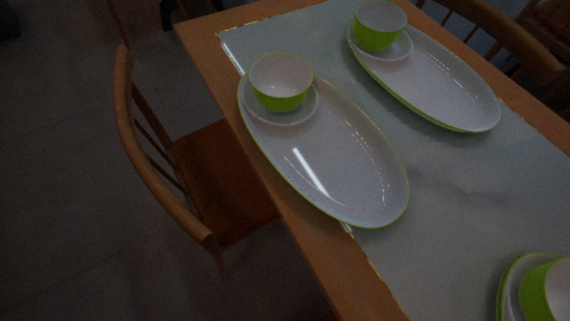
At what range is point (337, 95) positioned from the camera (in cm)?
49.6

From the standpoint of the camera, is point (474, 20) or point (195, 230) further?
point (474, 20)

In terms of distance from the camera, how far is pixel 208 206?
718mm

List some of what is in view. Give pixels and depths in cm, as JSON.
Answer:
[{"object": "oval divided plate", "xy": [438, 96], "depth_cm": 53.5}, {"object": "wooden chair", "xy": [209, 152], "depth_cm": 79.7}]

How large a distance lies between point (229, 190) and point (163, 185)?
0.326 meters

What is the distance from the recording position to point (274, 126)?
0.457 metres

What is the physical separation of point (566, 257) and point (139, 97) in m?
0.797

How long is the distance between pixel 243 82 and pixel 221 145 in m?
0.351

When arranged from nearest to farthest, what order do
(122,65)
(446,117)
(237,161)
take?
(446,117)
(122,65)
(237,161)

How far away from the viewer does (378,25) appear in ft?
2.010

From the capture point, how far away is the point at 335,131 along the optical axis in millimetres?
480

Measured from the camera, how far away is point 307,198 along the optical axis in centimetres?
38.6

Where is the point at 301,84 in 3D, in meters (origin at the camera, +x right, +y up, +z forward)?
(0.032, 0.146, 0.502)

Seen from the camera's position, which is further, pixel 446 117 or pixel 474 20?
pixel 474 20

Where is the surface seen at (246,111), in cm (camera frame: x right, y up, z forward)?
(-7.1, 8.8, 47.4)

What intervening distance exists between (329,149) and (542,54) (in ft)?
1.966

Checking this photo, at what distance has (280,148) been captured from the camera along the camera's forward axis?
45.7cm

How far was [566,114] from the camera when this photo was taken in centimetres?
118.5
